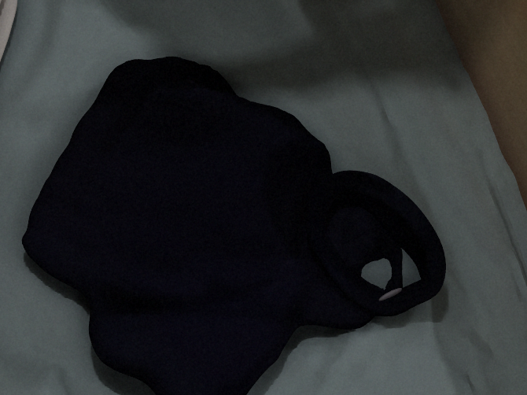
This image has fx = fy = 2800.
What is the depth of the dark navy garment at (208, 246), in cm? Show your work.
Physical size ≈ 20.5 cm
Endpoints: (63, 152), (335, 328)
Size in pixels = √((335 - 63)² + (328 - 152)²) = 324 px
Depth = focal length · physical size / size in pixels = 2800 · 20.5 / 324 = 177.2 cm
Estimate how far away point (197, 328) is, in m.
1.731
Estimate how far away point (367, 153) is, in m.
1.842
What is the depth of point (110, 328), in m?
1.720
